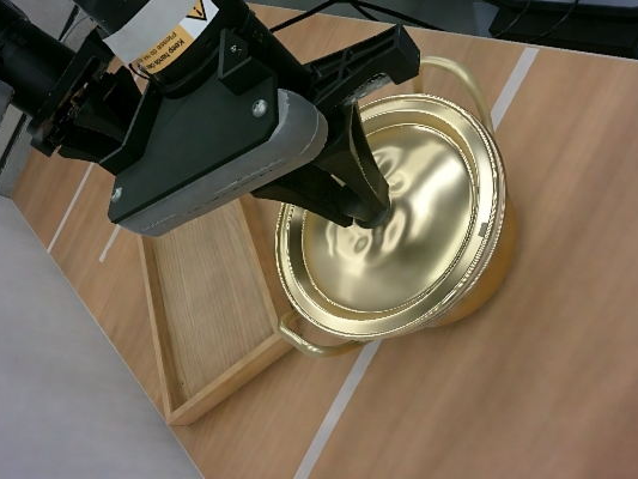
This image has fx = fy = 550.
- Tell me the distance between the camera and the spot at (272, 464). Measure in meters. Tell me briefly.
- 0.457m from the camera.
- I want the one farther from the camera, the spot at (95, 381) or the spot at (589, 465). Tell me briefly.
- The farther one is the spot at (95, 381).
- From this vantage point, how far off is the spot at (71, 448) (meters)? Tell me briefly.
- Close to 0.442m.
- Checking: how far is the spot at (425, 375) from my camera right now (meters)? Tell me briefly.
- Close to 0.392m.
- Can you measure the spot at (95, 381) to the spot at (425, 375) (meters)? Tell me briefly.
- I get 0.349m.
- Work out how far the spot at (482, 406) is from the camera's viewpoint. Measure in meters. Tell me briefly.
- Depth: 0.360m.
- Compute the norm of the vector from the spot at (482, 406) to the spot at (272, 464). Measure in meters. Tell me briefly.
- My estimate is 0.190m.
